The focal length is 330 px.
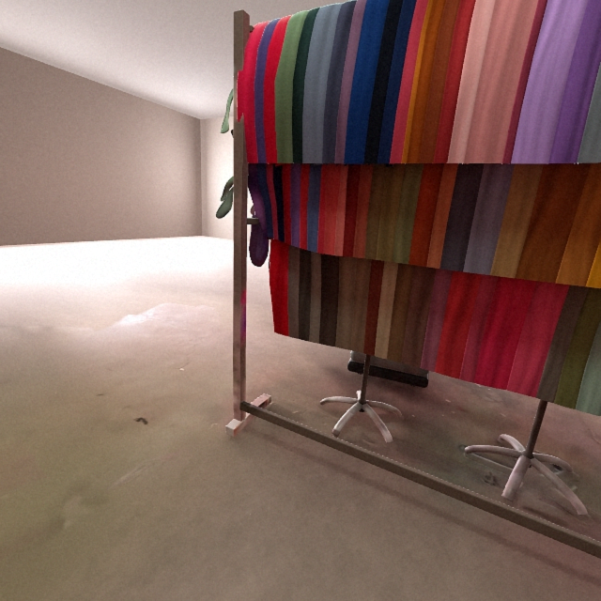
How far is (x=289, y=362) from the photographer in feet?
7.379

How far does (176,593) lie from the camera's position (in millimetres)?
881

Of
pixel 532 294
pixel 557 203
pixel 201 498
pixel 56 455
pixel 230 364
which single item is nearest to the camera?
pixel 557 203

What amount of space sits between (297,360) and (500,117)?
70.04 inches

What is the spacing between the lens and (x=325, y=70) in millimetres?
1046

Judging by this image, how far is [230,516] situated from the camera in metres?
1.113

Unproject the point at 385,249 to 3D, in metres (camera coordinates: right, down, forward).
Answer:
(0.297, -0.179, 1.151)

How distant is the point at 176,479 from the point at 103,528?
25.7 cm

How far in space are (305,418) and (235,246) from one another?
0.927 metres

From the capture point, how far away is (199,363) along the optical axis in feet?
7.065

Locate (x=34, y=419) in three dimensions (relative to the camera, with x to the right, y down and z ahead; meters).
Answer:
(-1.234, 0.551, 1.525)

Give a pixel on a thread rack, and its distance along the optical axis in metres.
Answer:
[241,411], 1.507 metres

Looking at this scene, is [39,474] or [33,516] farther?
[39,474]

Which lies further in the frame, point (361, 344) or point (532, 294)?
point (361, 344)

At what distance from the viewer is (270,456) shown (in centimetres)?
138.9

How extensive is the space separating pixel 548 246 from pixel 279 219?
898 millimetres

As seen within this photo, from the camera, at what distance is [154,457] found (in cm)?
134.3

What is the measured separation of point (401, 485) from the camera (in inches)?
50.51
